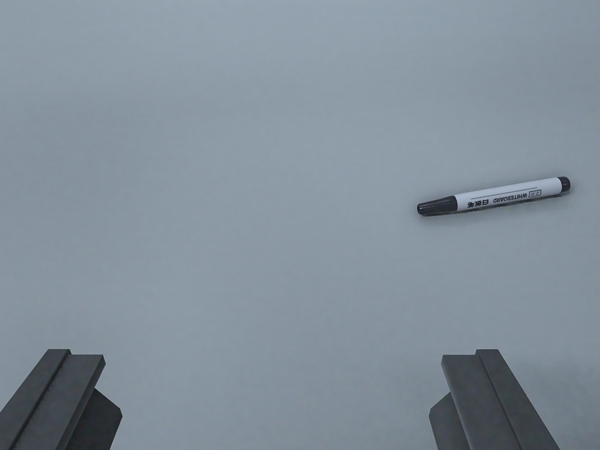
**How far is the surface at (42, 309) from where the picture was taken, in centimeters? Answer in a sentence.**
It's about 38.4 cm away.

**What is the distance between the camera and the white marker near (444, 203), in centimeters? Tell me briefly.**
38.7 cm.

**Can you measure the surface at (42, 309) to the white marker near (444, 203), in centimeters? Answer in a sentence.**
My estimate is 36.0 cm.

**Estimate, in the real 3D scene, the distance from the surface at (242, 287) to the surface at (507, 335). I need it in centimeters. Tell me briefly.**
About 22.7 cm.

